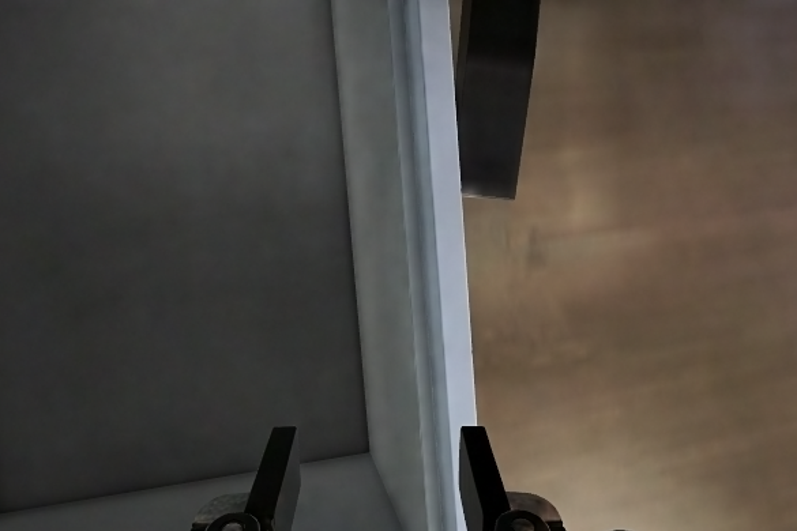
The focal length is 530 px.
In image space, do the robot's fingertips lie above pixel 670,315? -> no
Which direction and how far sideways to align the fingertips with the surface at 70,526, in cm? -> left by 25.6
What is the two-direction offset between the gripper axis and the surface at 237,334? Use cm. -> left by 13.6; down by 9.8
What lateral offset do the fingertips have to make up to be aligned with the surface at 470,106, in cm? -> right by 8.1
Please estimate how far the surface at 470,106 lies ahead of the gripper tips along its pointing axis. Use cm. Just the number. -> 38.7
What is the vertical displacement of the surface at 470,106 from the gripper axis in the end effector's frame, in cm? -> up by 10.4
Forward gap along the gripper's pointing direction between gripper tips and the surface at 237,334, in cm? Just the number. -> 31.7
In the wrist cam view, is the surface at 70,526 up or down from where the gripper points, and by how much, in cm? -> down by 22.5
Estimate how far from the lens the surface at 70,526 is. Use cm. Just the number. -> 43.5
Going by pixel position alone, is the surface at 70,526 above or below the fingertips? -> below
